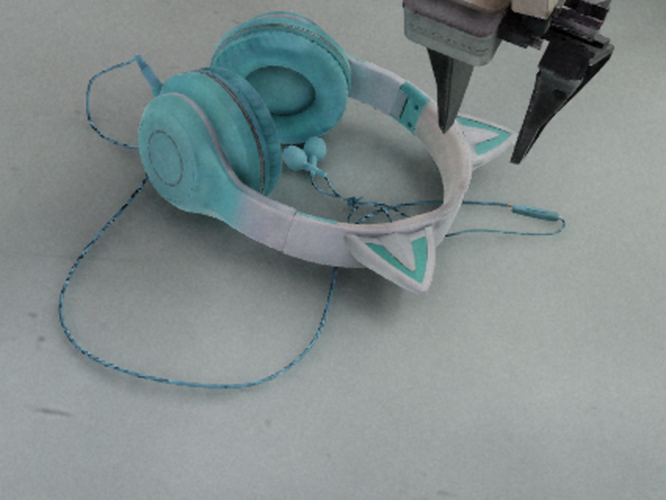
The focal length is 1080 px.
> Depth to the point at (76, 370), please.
Around 52.4 cm
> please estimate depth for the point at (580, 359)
Around 57.1 cm
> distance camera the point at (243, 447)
Around 49.9 cm
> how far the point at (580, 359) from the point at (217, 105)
Around 23.5 cm
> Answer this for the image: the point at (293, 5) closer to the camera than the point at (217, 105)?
No
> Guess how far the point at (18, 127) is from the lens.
Around 68.3 cm
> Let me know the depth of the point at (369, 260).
Around 57.2 cm
